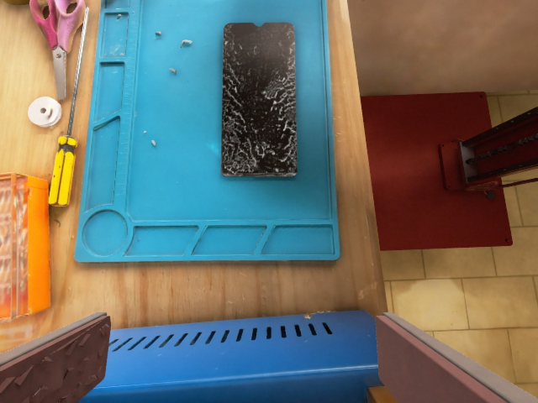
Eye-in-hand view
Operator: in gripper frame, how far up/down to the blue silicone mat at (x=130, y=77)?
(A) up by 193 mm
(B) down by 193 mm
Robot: A
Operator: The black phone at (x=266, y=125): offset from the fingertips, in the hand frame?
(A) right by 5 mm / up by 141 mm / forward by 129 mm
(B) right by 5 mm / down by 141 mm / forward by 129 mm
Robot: A
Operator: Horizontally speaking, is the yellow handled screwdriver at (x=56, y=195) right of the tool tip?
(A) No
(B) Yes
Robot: A
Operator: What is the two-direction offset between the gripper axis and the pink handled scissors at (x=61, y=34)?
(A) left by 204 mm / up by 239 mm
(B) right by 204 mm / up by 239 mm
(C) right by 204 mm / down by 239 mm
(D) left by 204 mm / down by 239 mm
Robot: A
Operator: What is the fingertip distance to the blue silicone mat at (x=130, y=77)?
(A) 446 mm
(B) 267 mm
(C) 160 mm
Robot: B
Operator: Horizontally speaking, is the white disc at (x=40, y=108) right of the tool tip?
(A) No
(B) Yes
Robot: A
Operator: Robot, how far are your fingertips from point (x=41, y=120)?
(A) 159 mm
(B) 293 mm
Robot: B
